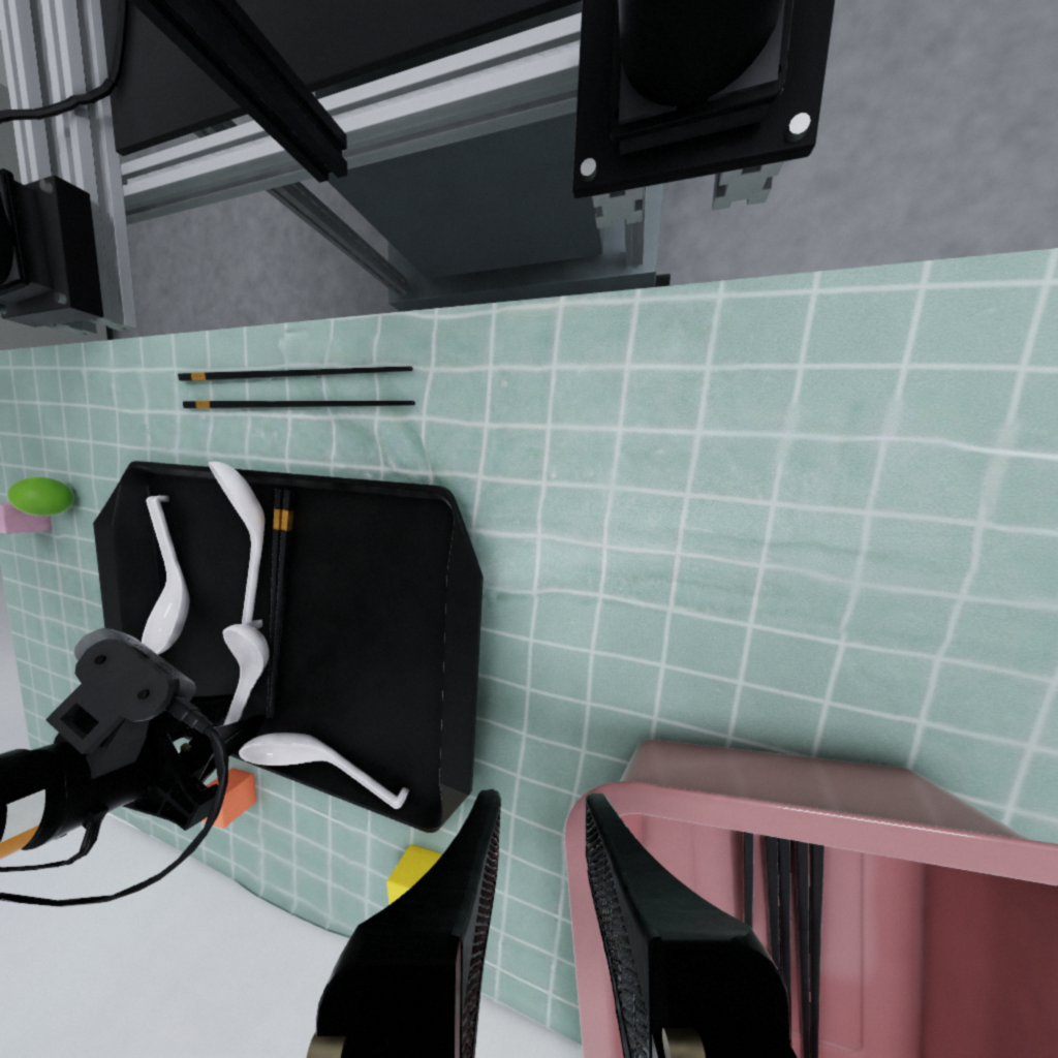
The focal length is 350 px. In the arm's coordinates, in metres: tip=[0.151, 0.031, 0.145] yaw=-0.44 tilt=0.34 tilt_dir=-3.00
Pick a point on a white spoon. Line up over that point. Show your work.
White spoon: pixel (164, 617)
Spot straight below the gripper: (586, 662)
Gap right in the image ≈ -0.428 m
Gap up in the image ≈ -0.009 m (as if seen from straight overhead; perspective puts the point's pixel above the landing spot)
Image right, in the arm's axes = (cos(yaw), sin(yaw)) = (cos(-0.44), sin(-0.44)) = (0.905, -0.426)
Image up, in the arm's axes = (-sin(yaw), cos(yaw)) = (0.426, 0.905)
Move = gap right · image right + gap up · image up = -0.428 · (0.905, -0.426) + (-0.009) · (0.426, 0.905) = (-0.391, 0.174) m
Goal = tip + move = (0.151, 0.031) + (-0.391, 0.174) = (-0.240, 0.205) m
Length of the move = √((-0.391)² + 0.174²) = 0.428 m
Lined up before the move (within 0.02 m)? 0.428 ≥ 0.02, so no
